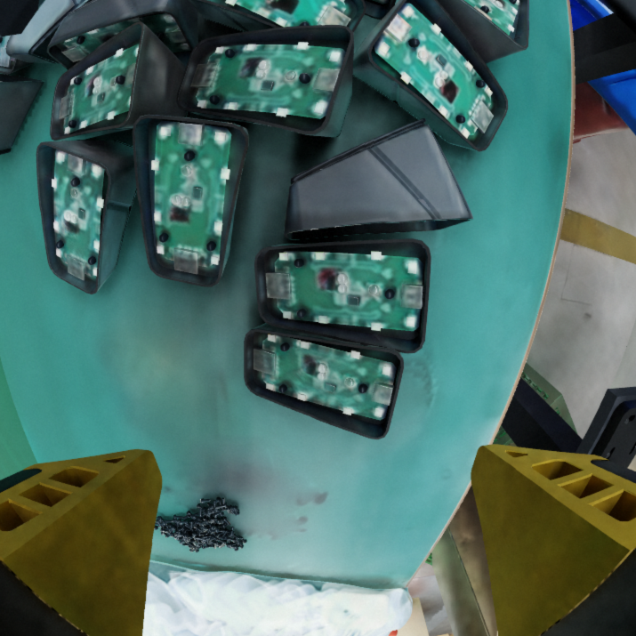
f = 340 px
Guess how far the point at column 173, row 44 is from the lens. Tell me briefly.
Estimated at 101 millimeters.
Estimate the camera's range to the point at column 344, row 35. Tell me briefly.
Approximately 86 millimeters.
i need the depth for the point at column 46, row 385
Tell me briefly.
It's roughly 170 millimeters from the lens.
